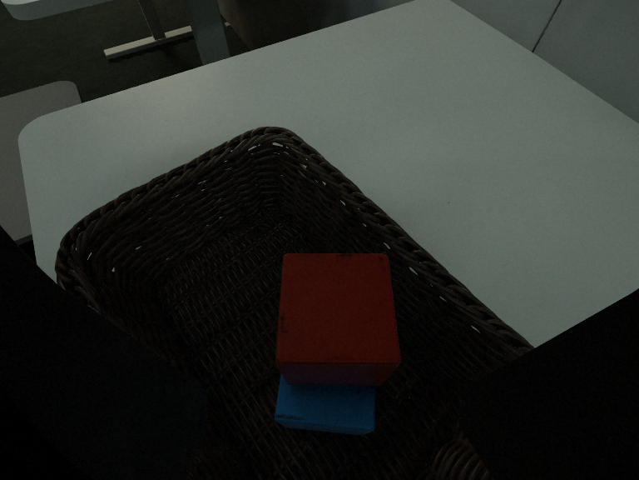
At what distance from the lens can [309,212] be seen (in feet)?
0.901

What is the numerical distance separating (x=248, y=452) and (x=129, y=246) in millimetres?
167

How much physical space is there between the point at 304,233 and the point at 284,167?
0.059 m

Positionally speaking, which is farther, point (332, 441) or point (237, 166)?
point (237, 166)

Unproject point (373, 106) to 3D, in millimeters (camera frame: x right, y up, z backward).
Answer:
(71, 178, -438)

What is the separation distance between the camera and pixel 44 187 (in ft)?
1.207

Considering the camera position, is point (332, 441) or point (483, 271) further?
point (483, 271)

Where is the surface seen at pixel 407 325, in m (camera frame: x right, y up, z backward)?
(0.062, -0.060, -0.233)

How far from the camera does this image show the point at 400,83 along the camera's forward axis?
1.517ft

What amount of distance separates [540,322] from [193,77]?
514 millimetres

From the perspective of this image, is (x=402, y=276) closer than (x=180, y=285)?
Yes

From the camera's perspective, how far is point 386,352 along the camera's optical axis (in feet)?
0.430

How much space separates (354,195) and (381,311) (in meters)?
0.112

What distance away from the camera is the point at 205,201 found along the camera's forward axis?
267 millimetres

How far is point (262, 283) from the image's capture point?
0.852 feet

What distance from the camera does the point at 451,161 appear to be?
1.272 ft

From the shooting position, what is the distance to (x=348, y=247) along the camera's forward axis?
25.0 cm
